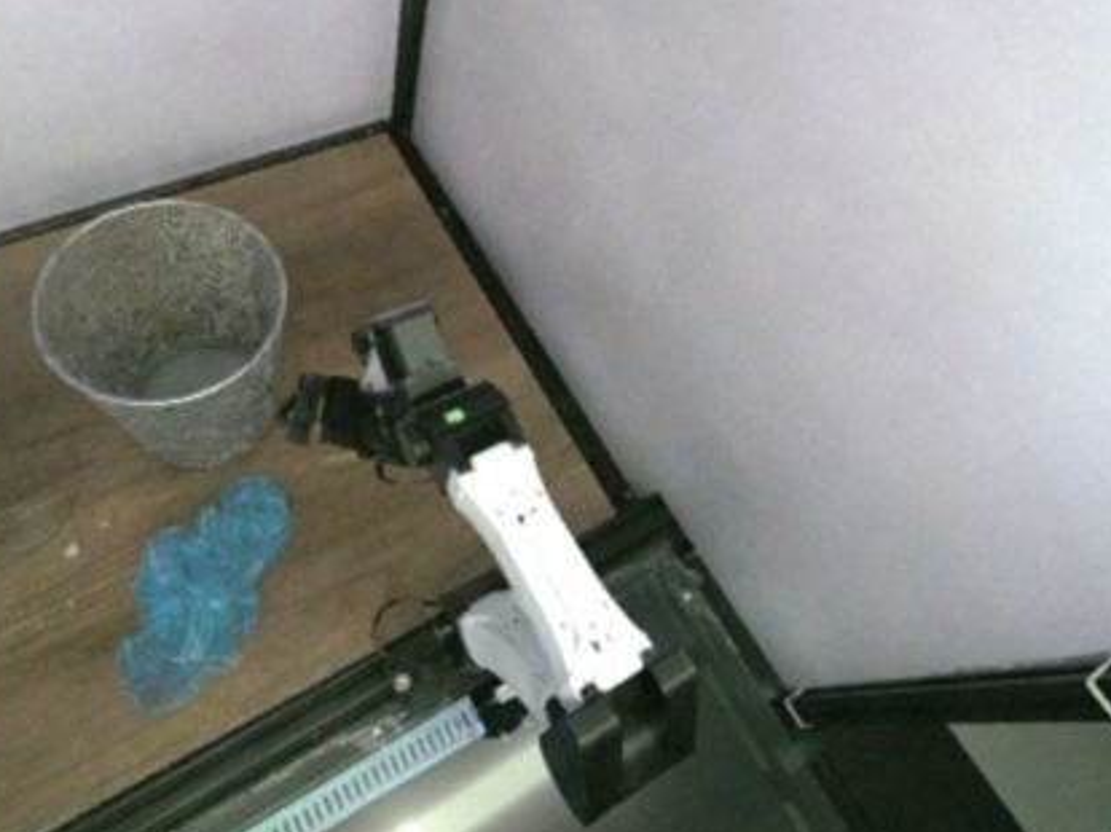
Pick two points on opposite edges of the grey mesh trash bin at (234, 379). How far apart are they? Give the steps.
Actual size: about 23.5 cm
Opposite edges: (102, 410), (254, 227)
Apparent size = sqrt((254 - 102)^2 + (410 - 227)^2) = 238 px
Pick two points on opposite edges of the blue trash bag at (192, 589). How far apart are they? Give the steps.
Actual size: about 13.8 cm
Opposite edges: (136, 569), (259, 613)
Apparent size = sqrt((259 - 136)^2 + (613 - 569)^2) = 131 px
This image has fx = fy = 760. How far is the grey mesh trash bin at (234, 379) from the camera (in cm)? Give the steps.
Distance = focal length * actual size / apparent size = 760 * 23.5 / 238 = 75.0 cm
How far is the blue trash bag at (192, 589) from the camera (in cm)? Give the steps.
Distance = focal length * actual size / apparent size = 760 * 13.8 / 131 = 80.1 cm
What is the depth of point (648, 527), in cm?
98.9
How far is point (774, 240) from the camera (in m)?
0.669
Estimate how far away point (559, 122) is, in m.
0.899
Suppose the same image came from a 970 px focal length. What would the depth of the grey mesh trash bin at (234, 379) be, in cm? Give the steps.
Distance = focal length * actual size / apparent size = 970 * 23.5 / 238 = 95.8 cm
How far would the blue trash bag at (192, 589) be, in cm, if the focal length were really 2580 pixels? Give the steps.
Distance = focal length * actual size / apparent size = 2580 * 13.8 / 131 = 271.8 cm
